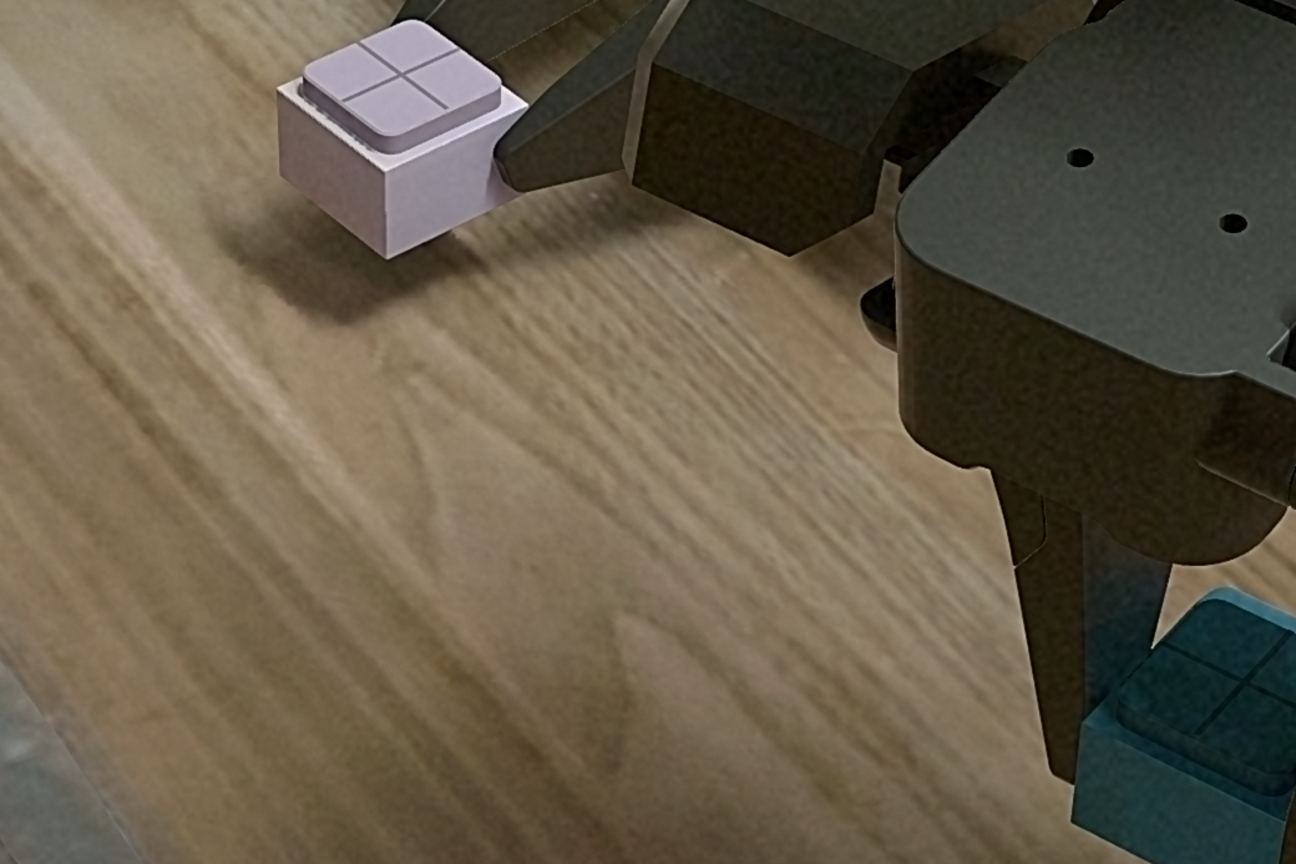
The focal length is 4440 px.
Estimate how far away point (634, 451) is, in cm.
75.4
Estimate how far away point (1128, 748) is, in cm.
59.6
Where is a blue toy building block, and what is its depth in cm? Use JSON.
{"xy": [1210, 789], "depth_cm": 59.0}
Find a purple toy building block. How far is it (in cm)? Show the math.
Pixel: (418, 106)
Endpoints: (295, 186), (504, 87)
Size in pixels = √((504 - 295)² + (186 - 87)²) = 231 px
Physical size ≈ 4.3 cm
Distance = focal length × physical size / size in pixels = 4440 × 4.3 / 231 = 82.6 cm
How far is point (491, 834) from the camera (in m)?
0.681
